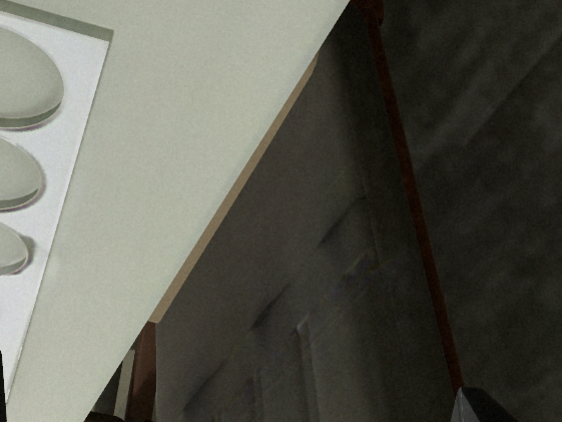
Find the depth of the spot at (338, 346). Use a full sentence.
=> The range from the camera to the spot at (338, 346) is 579 millimetres.
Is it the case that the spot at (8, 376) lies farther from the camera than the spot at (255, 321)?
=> no
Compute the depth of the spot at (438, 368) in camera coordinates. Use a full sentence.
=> From the viewpoint of this photo, the spot at (438, 368) is 519 millimetres away.
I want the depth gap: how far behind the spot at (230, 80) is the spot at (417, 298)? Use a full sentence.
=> Along the depth axis, the spot at (417, 298) lies beyond the spot at (230, 80) by 278 millimetres.
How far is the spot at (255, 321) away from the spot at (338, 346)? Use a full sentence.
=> The Euclidean distance from the spot at (255, 321) to the spot at (338, 346) measures 146 millimetres.
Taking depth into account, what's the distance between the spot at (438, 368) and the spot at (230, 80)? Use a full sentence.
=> Going straight from the spot at (438, 368) to the spot at (230, 80) covers 306 millimetres.
